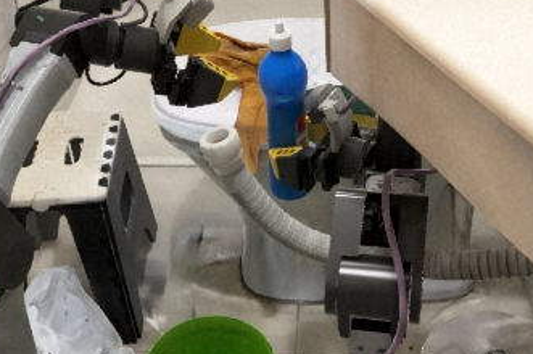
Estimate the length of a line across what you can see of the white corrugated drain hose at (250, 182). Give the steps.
True size ≈ 22.5 cm
Edges: (206, 132), (320, 262)
Size in the image = √((320 − 206)² + (262 − 132)²) = 173 px
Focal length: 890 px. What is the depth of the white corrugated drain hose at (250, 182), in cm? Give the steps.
Depth = focal length × true size / size in the image = 890 × 22.5 / 173 = 115.8 cm
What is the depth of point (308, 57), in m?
1.520
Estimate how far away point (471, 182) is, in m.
0.656
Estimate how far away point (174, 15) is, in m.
1.053
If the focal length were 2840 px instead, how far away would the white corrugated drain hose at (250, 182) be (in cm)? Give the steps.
Depth = focal length × true size / size in the image = 2840 × 22.5 / 173 = 369.4 cm
